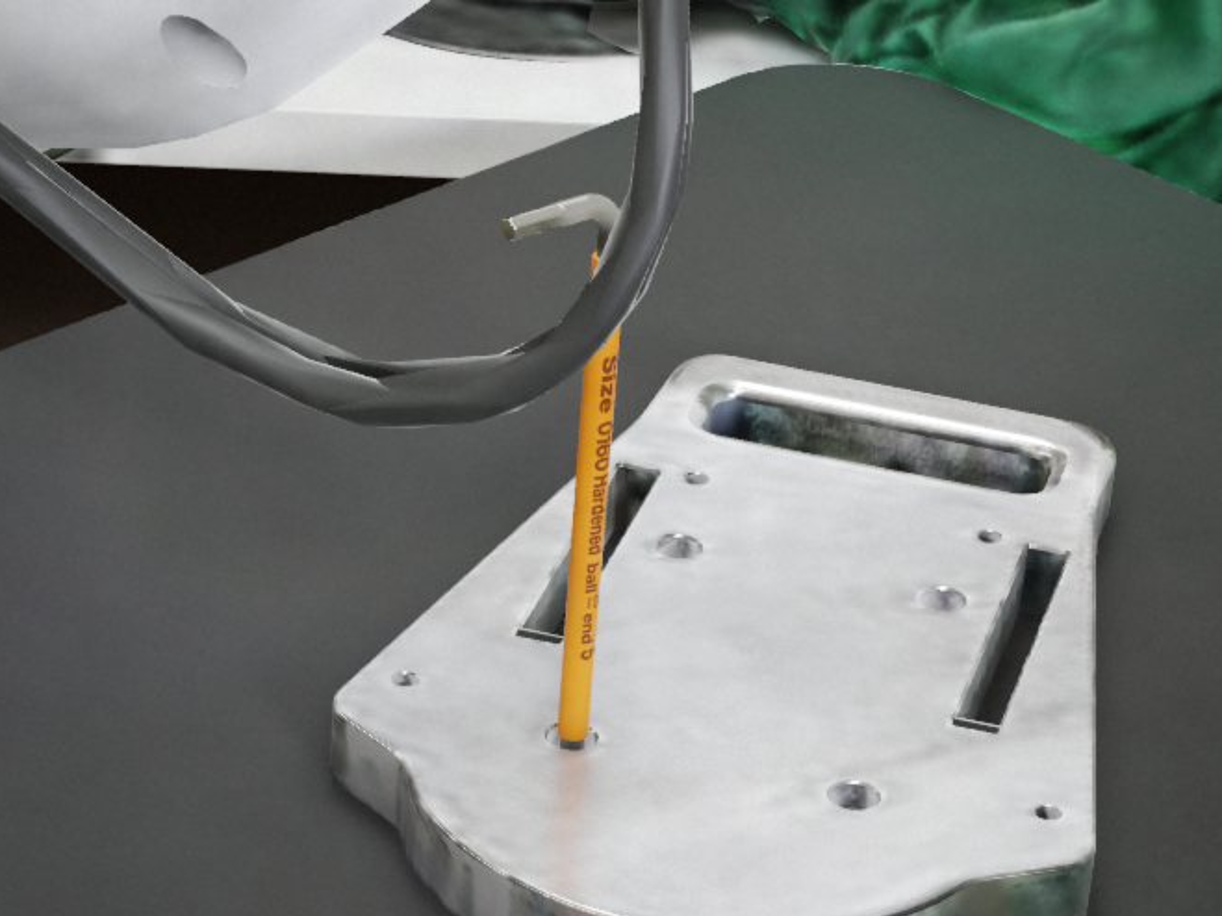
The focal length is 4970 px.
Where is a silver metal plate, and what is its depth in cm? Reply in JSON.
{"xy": [770, 844], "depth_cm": 116.9}
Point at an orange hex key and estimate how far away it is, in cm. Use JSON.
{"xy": [598, 479], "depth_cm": 116.5}
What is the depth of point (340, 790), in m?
1.21
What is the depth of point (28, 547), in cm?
130.2
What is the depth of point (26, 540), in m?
1.30
